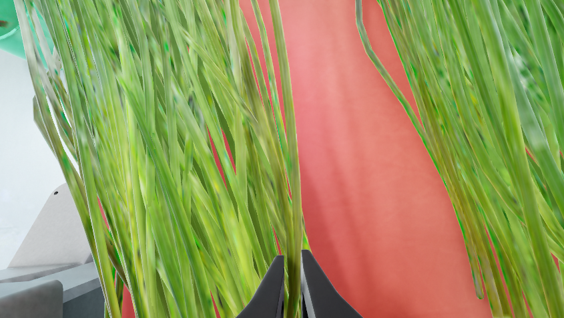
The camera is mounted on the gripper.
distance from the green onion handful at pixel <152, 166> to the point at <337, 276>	11 cm.
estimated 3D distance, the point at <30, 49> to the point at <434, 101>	21 cm.
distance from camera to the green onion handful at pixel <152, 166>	13 cm.
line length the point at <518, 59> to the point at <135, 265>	21 cm.
